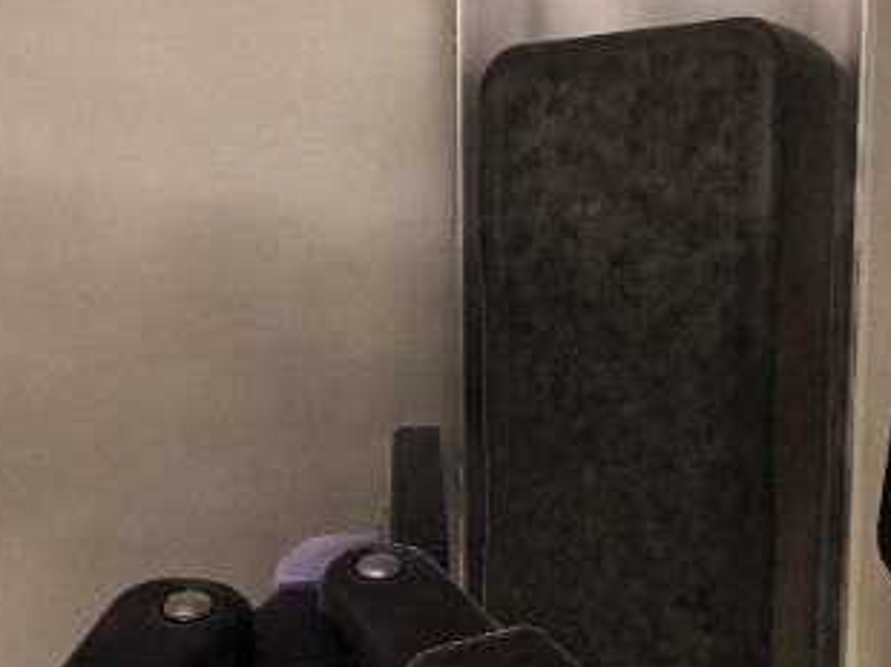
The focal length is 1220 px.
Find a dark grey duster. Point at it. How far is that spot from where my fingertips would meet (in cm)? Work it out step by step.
Where the fingertips would meet: at (657, 468), depth: about 17.2 cm
Dark grey duster: at (702, 150), depth: about 17.1 cm
Ahead = object depth - fingertip depth = 17.1 - 17.2 = -0.1 cm
Right of the fingertips: about 0.6 cm
Down from the fingertips: about -4.5 cm
Total distance = sqrt(ahead^2 + right^2 + down^2) = sqrt((-0.1)^2 + 0.6^2 + (-4.5)^2) = 4.5 cm
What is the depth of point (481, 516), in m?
0.207
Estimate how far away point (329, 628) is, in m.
0.121
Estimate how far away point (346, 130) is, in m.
0.176
